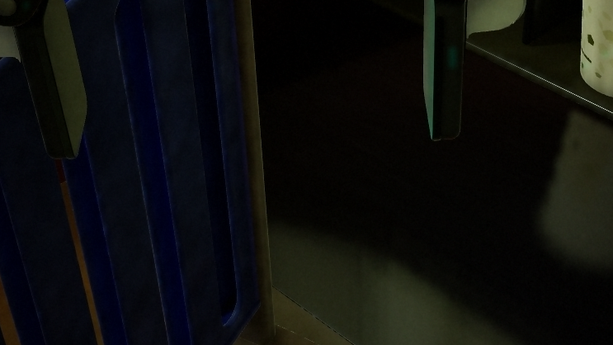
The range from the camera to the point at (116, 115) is 343 mm.
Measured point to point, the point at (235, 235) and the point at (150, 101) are 87 mm apart.
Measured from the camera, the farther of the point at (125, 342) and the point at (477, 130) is the point at (477, 130).
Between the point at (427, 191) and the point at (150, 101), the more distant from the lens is the point at (427, 191).
